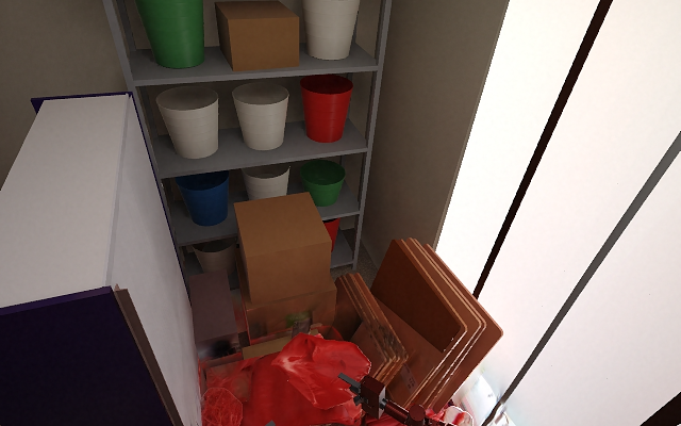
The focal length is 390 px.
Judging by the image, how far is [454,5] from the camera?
1664mm

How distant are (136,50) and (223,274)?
1.214m

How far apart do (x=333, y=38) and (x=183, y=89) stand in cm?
84.3

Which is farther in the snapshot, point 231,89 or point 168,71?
point 231,89

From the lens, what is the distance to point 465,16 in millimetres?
1614

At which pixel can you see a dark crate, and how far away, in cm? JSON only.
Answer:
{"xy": [203, 297], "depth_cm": 201.5}

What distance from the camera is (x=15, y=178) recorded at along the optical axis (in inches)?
36.85

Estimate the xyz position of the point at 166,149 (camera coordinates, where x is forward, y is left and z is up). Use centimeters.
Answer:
(216.1, 95.5, 34.7)

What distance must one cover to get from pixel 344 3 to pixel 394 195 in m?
1.151

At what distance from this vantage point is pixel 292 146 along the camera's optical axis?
7.466 ft

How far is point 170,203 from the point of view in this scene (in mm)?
2548

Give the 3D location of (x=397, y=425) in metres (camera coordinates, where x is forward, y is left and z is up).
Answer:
(2.050, -0.296, -1.105)

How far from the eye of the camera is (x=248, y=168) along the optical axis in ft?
8.103

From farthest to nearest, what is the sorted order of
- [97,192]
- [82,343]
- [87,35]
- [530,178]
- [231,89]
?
[231,89] → [87,35] → [530,178] → [97,192] → [82,343]

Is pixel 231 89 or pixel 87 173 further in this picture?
pixel 231 89

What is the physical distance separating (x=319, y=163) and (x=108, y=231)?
1.947 m

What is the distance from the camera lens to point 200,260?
259.1 centimetres

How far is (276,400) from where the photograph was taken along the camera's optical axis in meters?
1.708
